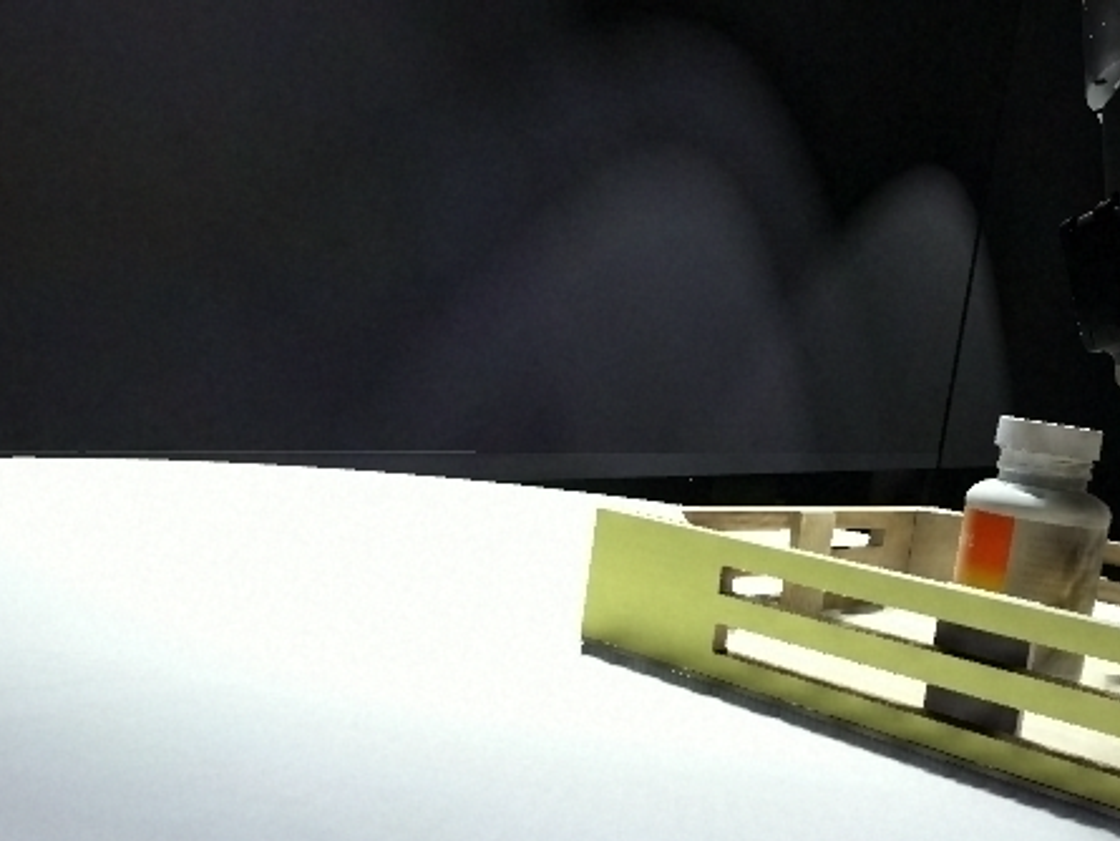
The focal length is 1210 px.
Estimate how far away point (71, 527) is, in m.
0.539
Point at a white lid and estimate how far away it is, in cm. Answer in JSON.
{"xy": [1080, 441], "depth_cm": 46.5}
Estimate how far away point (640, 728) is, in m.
0.354
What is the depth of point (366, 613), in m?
0.452
